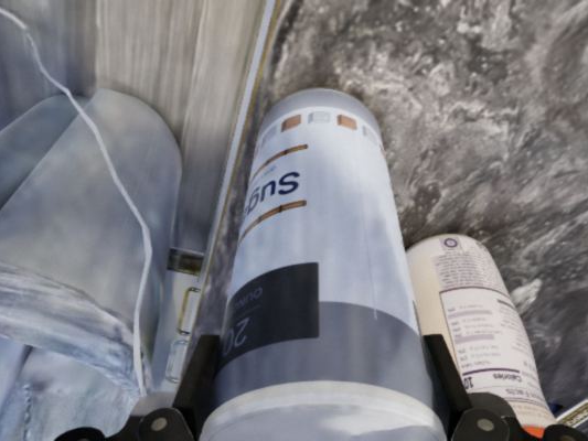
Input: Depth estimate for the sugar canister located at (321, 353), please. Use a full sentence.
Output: The depth of the sugar canister located at (321, 353) is 123 mm.
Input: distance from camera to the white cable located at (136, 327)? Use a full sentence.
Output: The z-distance from the camera to the white cable located at (136, 327) is 558 mm.
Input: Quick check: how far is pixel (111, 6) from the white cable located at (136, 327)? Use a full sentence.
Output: The 3D distance between pixel (111, 6) and the white cable located at (136, 327) comes to 794 mm.
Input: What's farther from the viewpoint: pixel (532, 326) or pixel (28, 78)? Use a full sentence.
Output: Of pixel (532, 326) and pixel (28, 78), the camera is farther from pixel (28, 78).
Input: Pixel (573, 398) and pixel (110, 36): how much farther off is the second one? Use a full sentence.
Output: With pixel (573, 398) set to zero depth, pixel (110, 36) sits at 592 mm.
